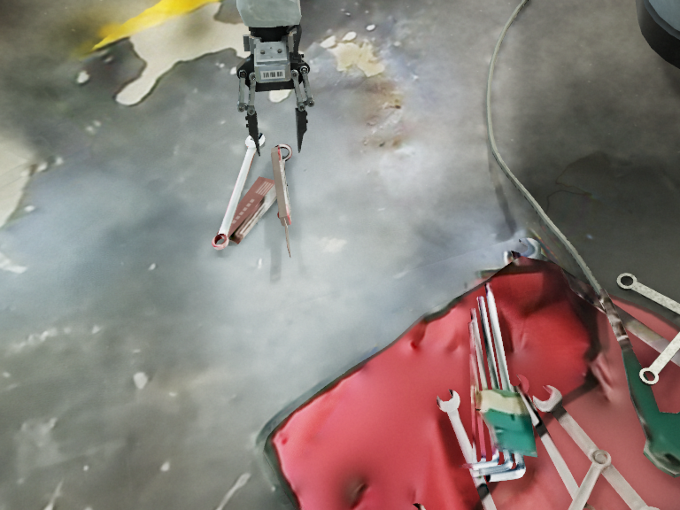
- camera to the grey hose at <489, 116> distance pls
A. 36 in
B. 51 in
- A
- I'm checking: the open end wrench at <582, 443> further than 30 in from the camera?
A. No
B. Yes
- A
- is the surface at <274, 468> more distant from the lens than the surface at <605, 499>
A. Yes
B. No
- A
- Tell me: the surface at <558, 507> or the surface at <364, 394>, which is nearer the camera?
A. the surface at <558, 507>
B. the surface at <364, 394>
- A
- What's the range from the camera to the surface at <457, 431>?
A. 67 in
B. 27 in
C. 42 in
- B
